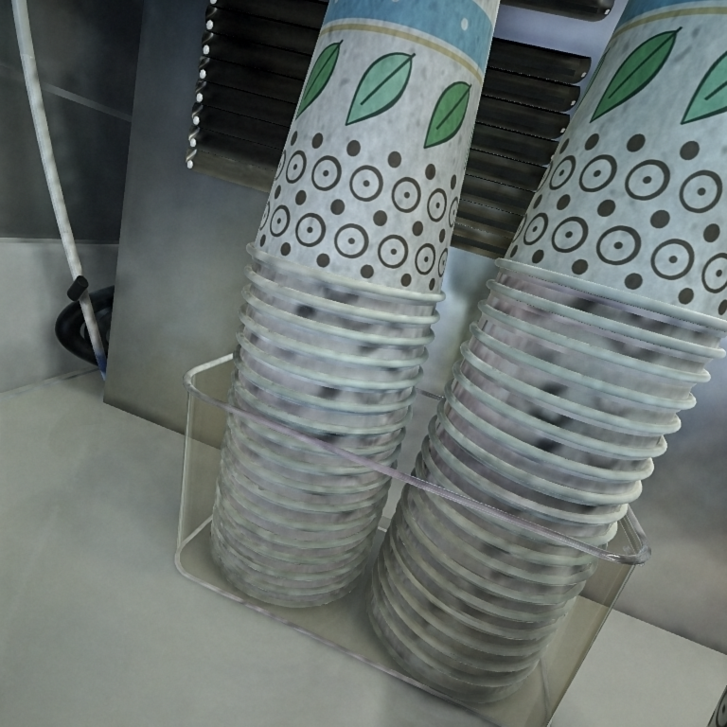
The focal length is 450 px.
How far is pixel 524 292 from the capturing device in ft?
0.512

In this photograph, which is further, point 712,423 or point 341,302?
point 712,423

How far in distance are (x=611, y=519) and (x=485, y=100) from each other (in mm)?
209

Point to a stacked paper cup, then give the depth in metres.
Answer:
(372,72), 0.147 metres

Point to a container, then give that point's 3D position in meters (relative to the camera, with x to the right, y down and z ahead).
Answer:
(486,567), at (0.047, 0.078, 0.171)

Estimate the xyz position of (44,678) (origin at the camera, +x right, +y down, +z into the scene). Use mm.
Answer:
(-115, 113, 161)

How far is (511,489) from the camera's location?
0.542 ft

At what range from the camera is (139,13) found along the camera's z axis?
0.338 m

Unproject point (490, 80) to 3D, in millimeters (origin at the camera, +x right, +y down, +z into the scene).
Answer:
(66, -146, 231)

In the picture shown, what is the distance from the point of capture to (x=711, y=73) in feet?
0.414

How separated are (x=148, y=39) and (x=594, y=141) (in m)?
0.268

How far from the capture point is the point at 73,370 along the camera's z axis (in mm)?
375

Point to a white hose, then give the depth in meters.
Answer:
(46, 148), 0.273 meters

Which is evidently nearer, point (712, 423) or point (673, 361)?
point (673, 361)

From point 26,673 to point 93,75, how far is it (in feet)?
1.185

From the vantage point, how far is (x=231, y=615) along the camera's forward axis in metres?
0.204

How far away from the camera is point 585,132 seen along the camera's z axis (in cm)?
15.0

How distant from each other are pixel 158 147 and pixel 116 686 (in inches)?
11.19

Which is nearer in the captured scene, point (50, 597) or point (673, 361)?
point (673, 361)

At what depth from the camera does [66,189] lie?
329 mm

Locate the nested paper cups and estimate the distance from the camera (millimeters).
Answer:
(466,421), 177 millimeters
